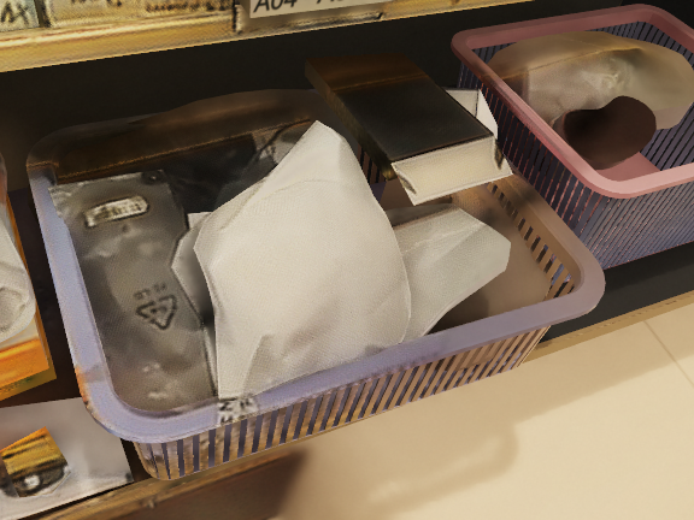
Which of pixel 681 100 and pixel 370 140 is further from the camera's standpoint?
pixel 681 100

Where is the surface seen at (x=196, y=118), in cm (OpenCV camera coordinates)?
(-12.8, -12.1, 59.3)

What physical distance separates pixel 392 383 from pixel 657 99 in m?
0.408

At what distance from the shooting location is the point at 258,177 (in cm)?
58.7

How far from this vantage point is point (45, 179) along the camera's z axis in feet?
1.724

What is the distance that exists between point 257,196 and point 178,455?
0.669 ft

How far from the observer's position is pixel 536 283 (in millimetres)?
572

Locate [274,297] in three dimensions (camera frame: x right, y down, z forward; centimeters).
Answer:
(-4.4, 2.3, 42.2)

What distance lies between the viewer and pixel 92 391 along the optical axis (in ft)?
1.347

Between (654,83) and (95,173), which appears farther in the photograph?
(654,83)

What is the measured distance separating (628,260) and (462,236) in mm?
294

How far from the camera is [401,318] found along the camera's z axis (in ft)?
1.538

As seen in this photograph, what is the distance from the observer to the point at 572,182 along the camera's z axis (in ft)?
1.979

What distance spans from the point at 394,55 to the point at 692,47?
0.381 m

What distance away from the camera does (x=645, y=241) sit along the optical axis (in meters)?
0.693

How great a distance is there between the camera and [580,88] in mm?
671

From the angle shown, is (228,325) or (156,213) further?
(156,213)
